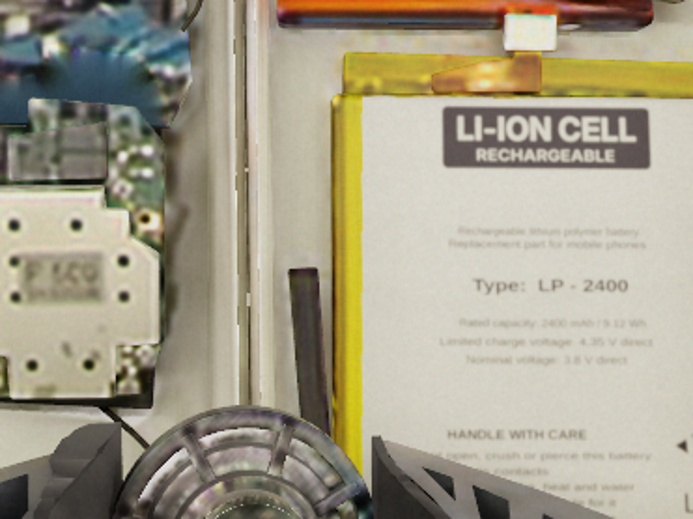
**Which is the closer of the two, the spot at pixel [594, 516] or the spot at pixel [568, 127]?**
The spot at pixel [594, 516]

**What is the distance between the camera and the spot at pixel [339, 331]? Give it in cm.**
~16.8 cm

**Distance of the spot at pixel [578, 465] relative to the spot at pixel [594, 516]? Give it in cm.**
~7.8 cm

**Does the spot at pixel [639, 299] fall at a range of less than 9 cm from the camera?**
No

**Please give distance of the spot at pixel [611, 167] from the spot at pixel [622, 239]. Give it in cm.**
~1.1 cm

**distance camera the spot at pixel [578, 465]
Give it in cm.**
~17.2 cm

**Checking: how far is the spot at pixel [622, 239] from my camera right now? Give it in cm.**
~17.4 cm

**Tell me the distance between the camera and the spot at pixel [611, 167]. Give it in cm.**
~17.4 cm

